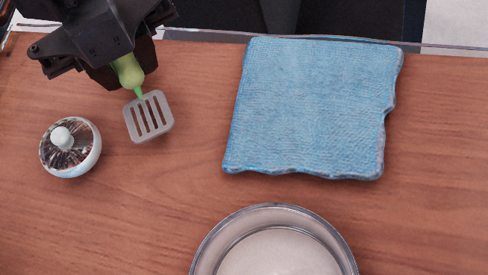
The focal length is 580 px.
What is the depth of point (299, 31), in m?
1.087
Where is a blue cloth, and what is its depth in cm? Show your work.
Location: (339, 133)
Endpoints: (235, 103), (387, 114)
Span in pixels = √((387 − 235)² + (114 − 103)²) = 152 px
Real span ≈ 10.2 cm
Depth = focal length × real span ÷ span in pixels = 580 × 10.2 ÷ 152 = 38.9 cm
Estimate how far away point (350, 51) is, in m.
0.405
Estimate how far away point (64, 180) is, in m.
0.424
